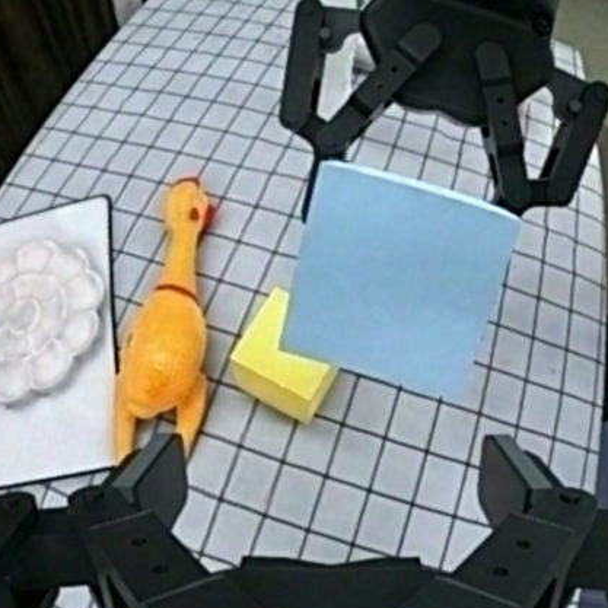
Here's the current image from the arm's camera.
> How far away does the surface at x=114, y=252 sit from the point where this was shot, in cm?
Around 52.9 cm
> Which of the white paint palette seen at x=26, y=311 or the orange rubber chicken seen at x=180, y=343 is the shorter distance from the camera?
The orange rubber chicken
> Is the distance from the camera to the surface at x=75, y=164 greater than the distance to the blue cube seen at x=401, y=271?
Yes
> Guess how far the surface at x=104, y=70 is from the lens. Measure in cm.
Around 67.7 cm
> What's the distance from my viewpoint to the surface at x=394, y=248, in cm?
Around 17.7 cm
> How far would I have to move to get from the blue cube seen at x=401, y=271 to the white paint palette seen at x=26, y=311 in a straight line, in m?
Around 0.440 m
